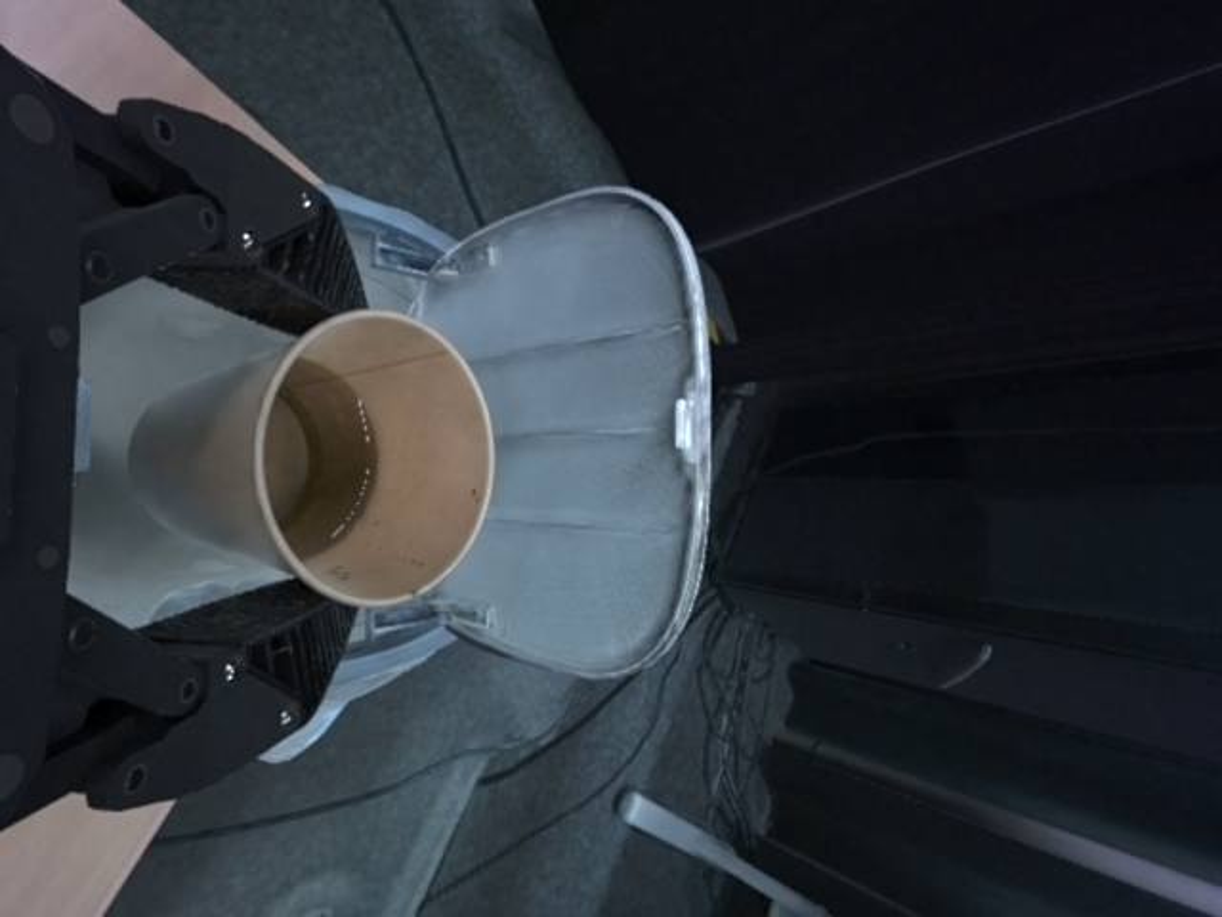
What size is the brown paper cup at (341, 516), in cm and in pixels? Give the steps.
Real span ≈ 6.6 cm
Opposite edges: (268, 351), (381, 607)
Apparent span = √((381 - 268)² + (607 - 351)²) = 280 px
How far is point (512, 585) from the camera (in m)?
0.24
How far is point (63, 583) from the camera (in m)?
0.07
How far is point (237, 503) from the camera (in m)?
0.14
